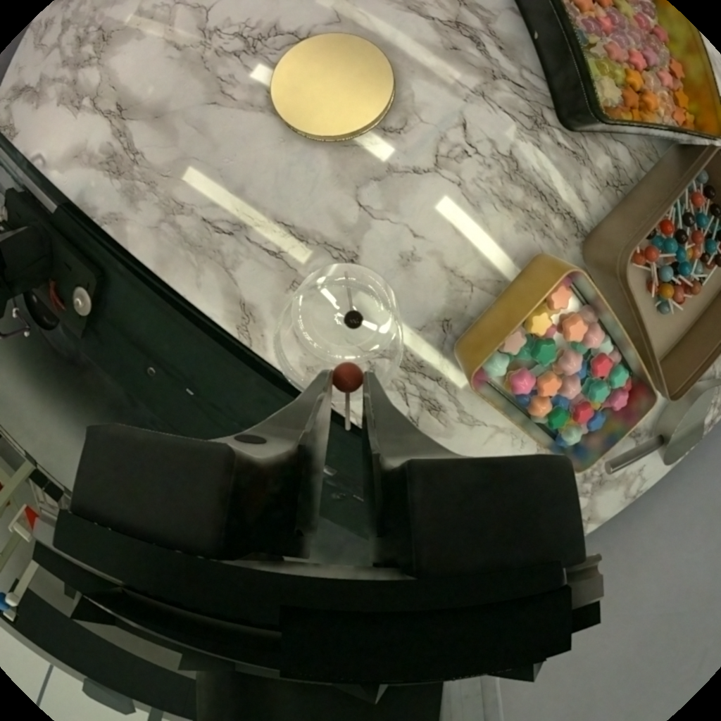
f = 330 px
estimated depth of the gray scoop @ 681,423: 29.3 cm.
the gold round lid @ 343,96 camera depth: 16.1 cm.
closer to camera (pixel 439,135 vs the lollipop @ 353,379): The lollipop @ 353,379.
